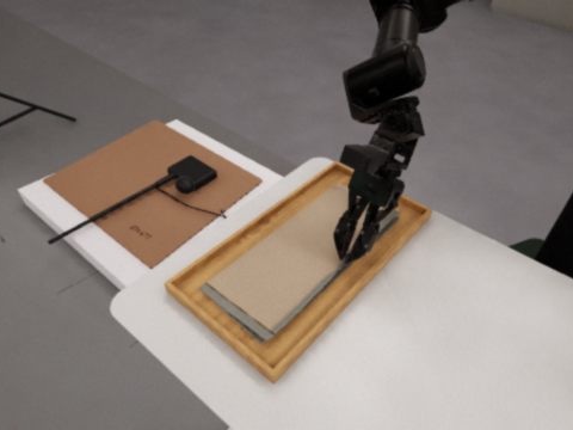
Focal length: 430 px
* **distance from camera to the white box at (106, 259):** 1.75m
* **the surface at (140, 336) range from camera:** 0.72m
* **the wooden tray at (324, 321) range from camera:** 0.70m
